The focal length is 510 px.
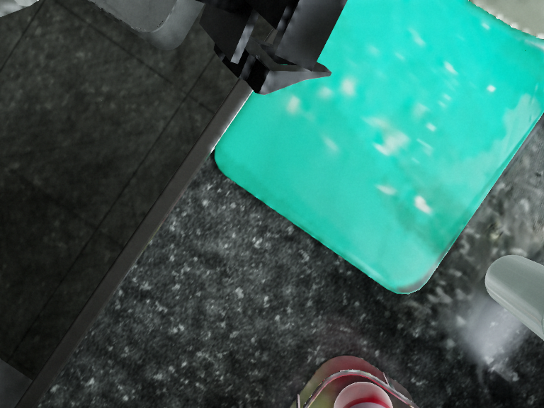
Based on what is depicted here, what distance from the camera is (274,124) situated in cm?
58.3

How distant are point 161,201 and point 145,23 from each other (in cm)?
66.4

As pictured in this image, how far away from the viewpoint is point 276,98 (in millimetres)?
580

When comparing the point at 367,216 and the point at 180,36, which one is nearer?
the point at 367,216

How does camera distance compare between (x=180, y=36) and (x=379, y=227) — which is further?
(x=180, y=36)

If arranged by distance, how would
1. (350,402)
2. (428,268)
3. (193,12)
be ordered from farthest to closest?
1. (193,12)
2. (428,268)
3. (350,402)

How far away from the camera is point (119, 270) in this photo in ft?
1.951

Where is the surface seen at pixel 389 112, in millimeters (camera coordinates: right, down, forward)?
(133, -103, 578)

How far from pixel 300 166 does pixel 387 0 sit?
20.7 centimetres

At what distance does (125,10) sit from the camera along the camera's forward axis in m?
1.101

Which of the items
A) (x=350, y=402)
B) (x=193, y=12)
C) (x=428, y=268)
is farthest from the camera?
(x=193, y=12)

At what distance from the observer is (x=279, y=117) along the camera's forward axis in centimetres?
58.2

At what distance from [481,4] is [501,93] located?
0.326ft

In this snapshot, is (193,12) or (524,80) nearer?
(524,80)

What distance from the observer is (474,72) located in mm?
571

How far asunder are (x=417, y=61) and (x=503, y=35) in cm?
9.8

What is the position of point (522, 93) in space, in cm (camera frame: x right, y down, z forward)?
(28.1, -12.5, 57.2)

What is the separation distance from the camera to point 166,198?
585 mm

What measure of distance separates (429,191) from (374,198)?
64 millimetres

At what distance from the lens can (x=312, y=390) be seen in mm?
616

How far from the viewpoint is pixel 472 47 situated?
0.569 m

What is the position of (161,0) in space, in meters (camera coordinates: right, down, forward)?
(-0.237, -0.439, 1.098)

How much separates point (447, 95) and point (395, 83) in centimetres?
6.0
